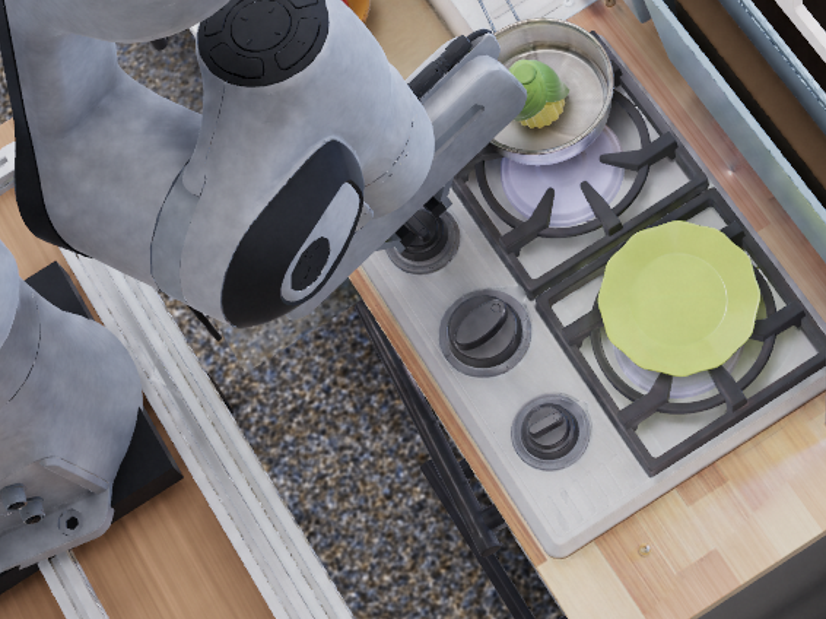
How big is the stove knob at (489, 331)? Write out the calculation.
Physical size ≈ 4.8 cm
Edges: (446, 331), (522, 331)
Apparent size = 522 - 446 = 76 px
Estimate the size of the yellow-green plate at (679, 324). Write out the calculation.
Physical size ≈ 9.7 cm
Edges: (624, 353), (734, 243)
Apparent size = sqrt((734 - 624)^2 + (353 - 243)^2) = 156 px
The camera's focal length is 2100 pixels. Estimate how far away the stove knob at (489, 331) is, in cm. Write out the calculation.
Distance = focal length * physical size / apparent size = 2100 * 4.8 / 76 = 132.6 cm
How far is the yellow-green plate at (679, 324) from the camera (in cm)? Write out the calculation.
Distance = focal length * physical size / apparent size = 2100 * 9.7 / 156 = 130.6 cm
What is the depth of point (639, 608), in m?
1.257
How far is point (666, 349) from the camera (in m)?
1.280
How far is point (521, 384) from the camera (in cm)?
131.2
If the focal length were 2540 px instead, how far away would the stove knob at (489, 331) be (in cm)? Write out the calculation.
Distance = focal length * physical size / apparent size = 2540 * 4.8 / 76 = 160.4 cm
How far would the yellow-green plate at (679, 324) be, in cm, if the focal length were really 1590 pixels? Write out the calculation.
Distance = focal length * physical size / apparent size = 1590 * 9.7 / 156 = 98.9 cm
